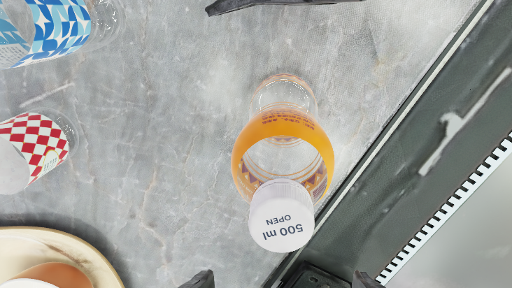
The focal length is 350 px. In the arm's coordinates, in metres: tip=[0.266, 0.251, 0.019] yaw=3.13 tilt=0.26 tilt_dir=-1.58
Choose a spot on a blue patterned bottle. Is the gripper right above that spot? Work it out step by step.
Blue patterned bottle: pixel (27, 25)
Where the gripper would land: (281, 240)
Gap right in the image ≈ -0.143 m
Gap up in the image ≈ 0.089 m
Image right, in the arm's axes = (cos(yaw), sin(yaw)) = (cos(3.13), sin(3.13)) = (-1.000, 0.012)
Image up, in the arm's axes = (-sin(yaw), cos(yaw)) = (-0.012, -1.000)
Move = gap right × image right + gap up × image up = -0.143 × (-1.000, 0.012) + 0.089 × (-0.012, -1.000) = (0.142, -0.091) m
Goal = tip + move = (0.266, 0.251) + (0.142, -0.091) = (0.408, 0.160) m
Length of the move = √(0.142² + (-0.091)²) = 0.169 m
Lined up (within 0.02 m)? 0.169 ≥ 0.02, so no
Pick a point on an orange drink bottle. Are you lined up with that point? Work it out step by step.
Orange drink bottle: pixel (289, 112)
Where the gripper would land: (281, 240)
Gap right in the image ≈ 0.006 m
Gap up in the image ≈ 0.038 m
Image right, in the arm's axes = (cos(yaw), sin(yaw)) = (cos(3.13), sin(3.13)) = (-1.000, 0.012)
Image up, in the arm's axes = (-sin(yaw), cos(yaw)) = (-0.012, -1.000)
Move = gap right × image right + gap up × image up = 0.006 × (-1.000, 0.012) + 0.038 × (-0.012, -1.000) = (-0.006, -0.038) m
Goal = tip + move = (0.266, 0.251) + (-0.006, -0.038) = (0.260, 0.213) m
Length of the move = √((-0.006)² + (-0.038)²) = 0.038 m
Lined up (within 0.02 m)? 0.038 ≥ 0.02, so no
